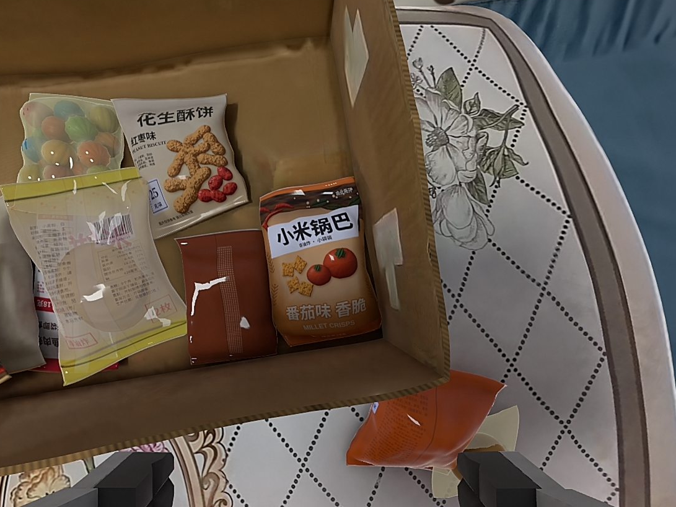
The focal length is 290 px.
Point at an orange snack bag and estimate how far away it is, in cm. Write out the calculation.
Pixel: (293, 227)
Edges: (304, 185), (331, 339)
Size in the image = sqrt((331 - 304)^2 + (339 - 185)^2) = 156 px
True size ≈ 11.3 cm
Distance from the camera = focal length * true size / size in the image = 290 * 11.3 / 156 = 21.0 cm
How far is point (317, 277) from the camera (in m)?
0.192
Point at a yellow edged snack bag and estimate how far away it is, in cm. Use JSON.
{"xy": [108, 304], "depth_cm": 17.5}
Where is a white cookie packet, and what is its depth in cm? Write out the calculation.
Pixel: (192, 189)
Edges: (169, 98), (205, 219)
Size in the image = sqrt((205 - 169)^2 + (219 - 98)^2) = 126 px
True size ≈ 9.0 cm
Distance from the camera = focal length * true size / size in the image = 290 * 9.0 / 126 = 20.7 cm
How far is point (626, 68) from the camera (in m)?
0.599
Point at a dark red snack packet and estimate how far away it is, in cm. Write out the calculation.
Pixel: (215, 284)
Edges: (218, 231), (234, 359)
Size in the image = sqrt((234 - 218)^2 + (359 - 231)^2) = 129 px
True size ≈ 9.4 cm
Distance from the camera = focal length * true size / size in the image = 290 * 9.4 / 129 = 21.1 cm
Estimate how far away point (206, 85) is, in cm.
23.0
